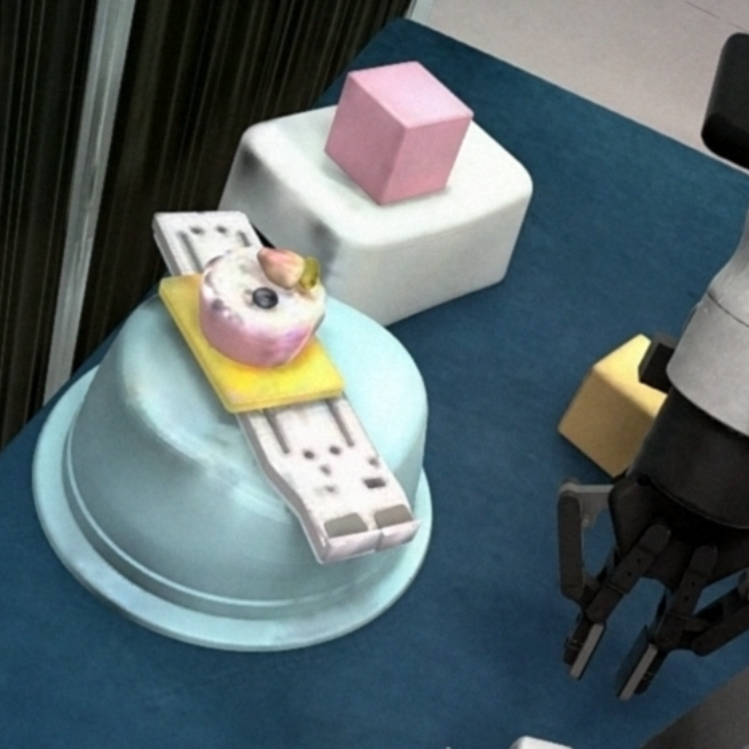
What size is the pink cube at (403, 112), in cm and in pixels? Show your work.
Real span ≈ 11.0 cm
Edges: (370, 197), (422, 65)
Span in pixels = √((422 − 370)² + (197 − 65)²) = 142 px
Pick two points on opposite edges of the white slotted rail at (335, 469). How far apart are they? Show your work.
Real span ≈ 6.2 cm
Edges: (283, 501), (374, 446)
Span in pixels = √((374 − 283)² + (501 − 446)²) = 106 px
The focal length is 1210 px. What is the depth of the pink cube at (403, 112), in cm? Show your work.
Distance from the camera = focal length × real span / span in pixels = 1210 × 11.0 / 142 = 93.7 cm
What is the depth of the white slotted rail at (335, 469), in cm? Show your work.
Distance from the camera = focal length × real span / span in pixels = 1210 × 6.2 / 106 = 70.8 cm
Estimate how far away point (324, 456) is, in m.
0.659
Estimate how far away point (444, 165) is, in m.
0.903
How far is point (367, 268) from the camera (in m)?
0.863
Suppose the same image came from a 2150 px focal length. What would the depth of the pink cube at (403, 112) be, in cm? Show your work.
Distance from the camera = focal length × real span / span in pixels = 2150 × 11.0 / 142 = 166.5 cm
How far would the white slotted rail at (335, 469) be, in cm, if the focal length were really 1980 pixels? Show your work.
Distance from the camera = focal length × real span / span in pixels = 1980 × 6.2 / 106 = 115.8 cm
